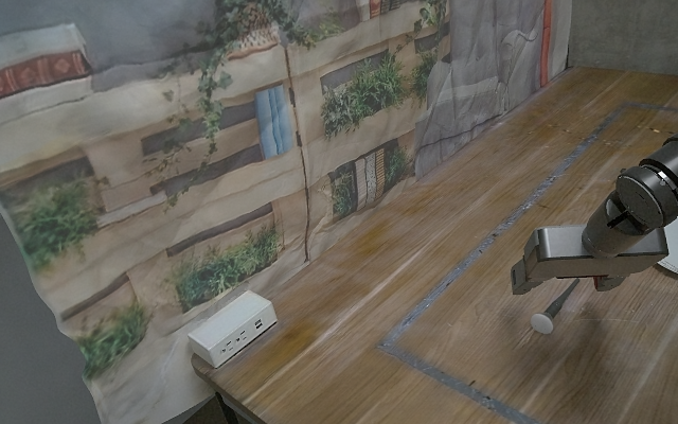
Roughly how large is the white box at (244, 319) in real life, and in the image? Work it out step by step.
Real span: about 15.1 cm
Edge pixels: (198, 354), (269, 301)
Span in pixels = sqrt((269 - 198)^2 + (354 - 301)^2) = 89 px
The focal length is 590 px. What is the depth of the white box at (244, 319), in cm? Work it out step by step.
Distance = focal length * real span / span in pixels = 590 * 15.1 / 89 = 100.1 cm
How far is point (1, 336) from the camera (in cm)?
153.4
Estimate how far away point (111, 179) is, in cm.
83.7
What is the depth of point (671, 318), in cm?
91.9
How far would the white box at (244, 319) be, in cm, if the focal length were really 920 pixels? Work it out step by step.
Distance = focal length * real span / span in pixels = 920 * 15.1 / 89 = 156.1 cm
